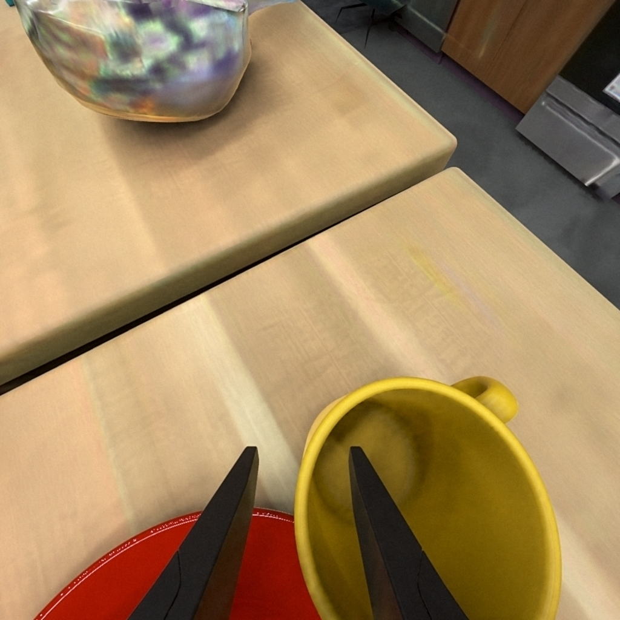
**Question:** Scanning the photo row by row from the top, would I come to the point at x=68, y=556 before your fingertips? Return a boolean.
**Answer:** false

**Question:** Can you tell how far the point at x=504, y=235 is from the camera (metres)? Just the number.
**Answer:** 0.25

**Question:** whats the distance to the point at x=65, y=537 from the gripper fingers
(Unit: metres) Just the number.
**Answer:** 0.18

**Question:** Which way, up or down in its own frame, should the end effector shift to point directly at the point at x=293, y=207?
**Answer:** up

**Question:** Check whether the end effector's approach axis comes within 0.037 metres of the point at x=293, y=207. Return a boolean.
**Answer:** false

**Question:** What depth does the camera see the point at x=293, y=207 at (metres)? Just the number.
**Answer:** 0.26

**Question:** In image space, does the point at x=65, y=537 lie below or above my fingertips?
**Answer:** below

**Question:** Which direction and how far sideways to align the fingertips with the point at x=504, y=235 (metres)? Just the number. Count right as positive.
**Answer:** 0.19

